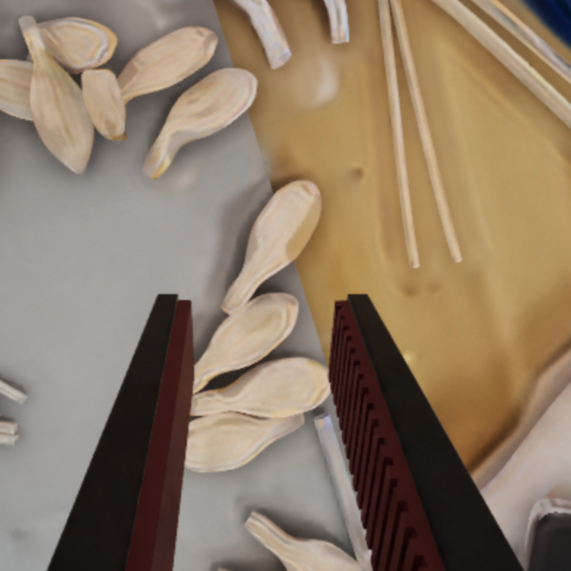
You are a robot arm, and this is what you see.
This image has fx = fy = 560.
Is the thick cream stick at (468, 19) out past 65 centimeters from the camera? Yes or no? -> No.
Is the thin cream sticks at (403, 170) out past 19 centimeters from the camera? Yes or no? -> Yes.
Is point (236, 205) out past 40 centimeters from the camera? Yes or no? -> No.
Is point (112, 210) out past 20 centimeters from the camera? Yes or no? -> Yes.
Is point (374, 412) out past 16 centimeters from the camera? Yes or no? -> No.
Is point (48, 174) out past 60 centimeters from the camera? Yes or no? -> No.
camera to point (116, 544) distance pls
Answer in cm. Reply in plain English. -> The estimated depth of point (116, 544) from the camera is 6.7 centimeters.
